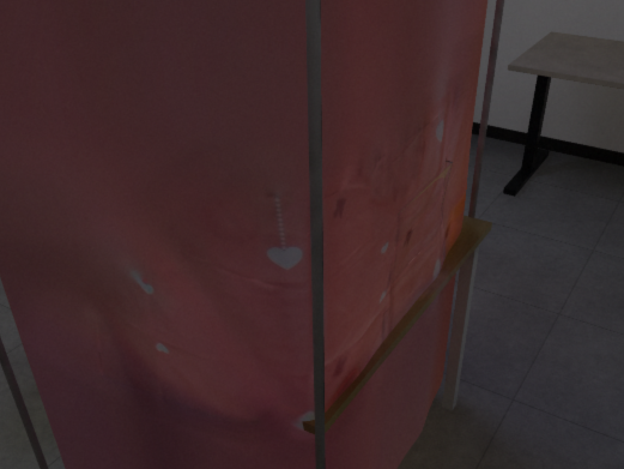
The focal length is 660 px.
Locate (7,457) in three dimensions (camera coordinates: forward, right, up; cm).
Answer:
(219.6, -100.8, -74.1)

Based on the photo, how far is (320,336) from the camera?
3.830 feet

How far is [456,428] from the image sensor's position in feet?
7.400

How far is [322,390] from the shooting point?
123.7 centimetres

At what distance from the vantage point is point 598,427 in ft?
7.363

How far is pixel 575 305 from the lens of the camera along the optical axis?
9.354ft

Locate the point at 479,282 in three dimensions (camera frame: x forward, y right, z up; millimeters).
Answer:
(3013, 769, -221)

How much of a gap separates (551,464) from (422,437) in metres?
0.428

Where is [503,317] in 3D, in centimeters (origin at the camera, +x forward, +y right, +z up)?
(278.9, 81.7, -35.3)

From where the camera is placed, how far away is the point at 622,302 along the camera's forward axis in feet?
9.382

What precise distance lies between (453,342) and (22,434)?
1.508 metres

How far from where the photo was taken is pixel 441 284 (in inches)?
68.02

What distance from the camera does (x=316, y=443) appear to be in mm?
1310

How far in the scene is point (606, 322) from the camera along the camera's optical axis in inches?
108.13

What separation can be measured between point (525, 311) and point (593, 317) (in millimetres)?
284
